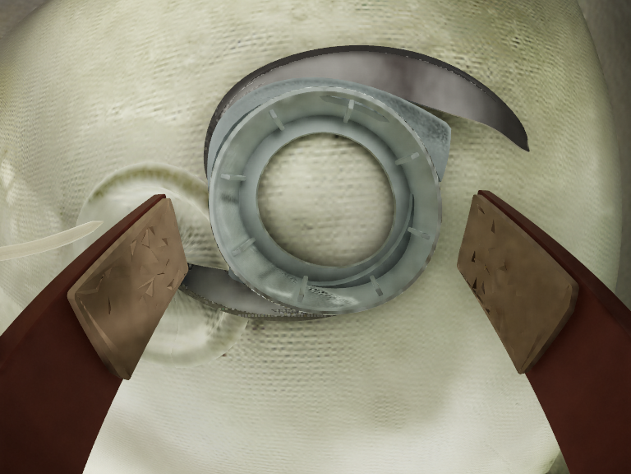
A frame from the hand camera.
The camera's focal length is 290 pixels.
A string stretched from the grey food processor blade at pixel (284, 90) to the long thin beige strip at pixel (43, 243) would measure 9.5 centimeters.
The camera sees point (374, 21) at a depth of 8.8 centimeters.
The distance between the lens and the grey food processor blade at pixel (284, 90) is 7.0 centimeters.
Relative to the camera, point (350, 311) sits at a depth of 7.9 centimeters.
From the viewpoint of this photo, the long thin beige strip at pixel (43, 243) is 6.8 centimeters away.
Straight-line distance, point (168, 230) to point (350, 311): 5.3 centimeters.
